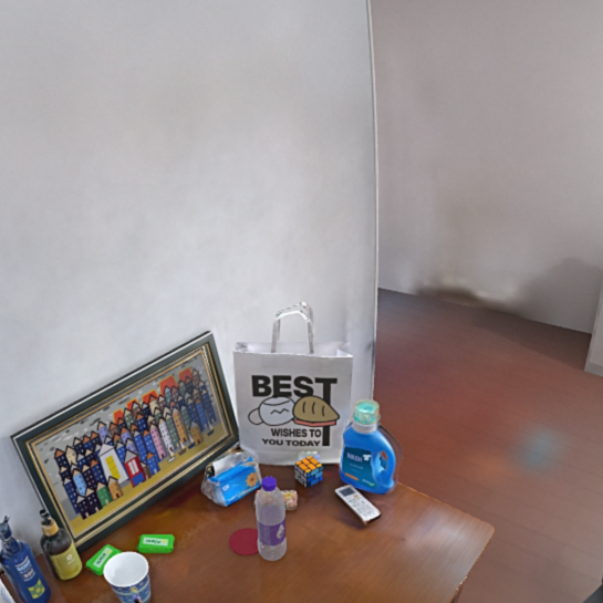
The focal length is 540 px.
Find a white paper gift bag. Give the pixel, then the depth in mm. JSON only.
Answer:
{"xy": [308, 405], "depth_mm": 1372}

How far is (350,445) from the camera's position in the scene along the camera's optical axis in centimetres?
131.1

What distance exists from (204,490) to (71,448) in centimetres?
37.2

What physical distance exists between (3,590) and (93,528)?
0.31m

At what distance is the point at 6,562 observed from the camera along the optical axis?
0.89 metres

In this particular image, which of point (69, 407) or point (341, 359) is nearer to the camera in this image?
point (69, 407)

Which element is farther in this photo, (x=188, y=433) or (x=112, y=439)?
(x=188, y=433)

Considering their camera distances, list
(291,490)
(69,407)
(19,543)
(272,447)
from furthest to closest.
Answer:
(272,447) > (291,490) > (69,407) > (19,543)

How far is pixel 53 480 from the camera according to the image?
3.562ft

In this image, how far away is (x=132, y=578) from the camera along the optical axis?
103.2 cm

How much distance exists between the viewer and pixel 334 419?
1380mm

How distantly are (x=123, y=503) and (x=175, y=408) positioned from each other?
0.28m

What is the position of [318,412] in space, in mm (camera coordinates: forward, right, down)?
(1376, 45, 283)

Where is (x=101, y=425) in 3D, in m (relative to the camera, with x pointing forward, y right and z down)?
(1.190, -0.466, 0.293)

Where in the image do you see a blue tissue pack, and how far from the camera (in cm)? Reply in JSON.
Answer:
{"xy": [242, 475], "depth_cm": 132.0}

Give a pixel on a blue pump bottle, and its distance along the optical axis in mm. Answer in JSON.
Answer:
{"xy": [29, 579], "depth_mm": 918}

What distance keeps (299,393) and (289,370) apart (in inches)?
2.78

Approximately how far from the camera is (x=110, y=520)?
1188 mm

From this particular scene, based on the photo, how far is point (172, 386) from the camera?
1.36 metres

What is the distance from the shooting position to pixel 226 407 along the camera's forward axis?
4.877ft

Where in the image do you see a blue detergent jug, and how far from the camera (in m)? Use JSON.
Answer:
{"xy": [368, 477], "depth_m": 1.309}
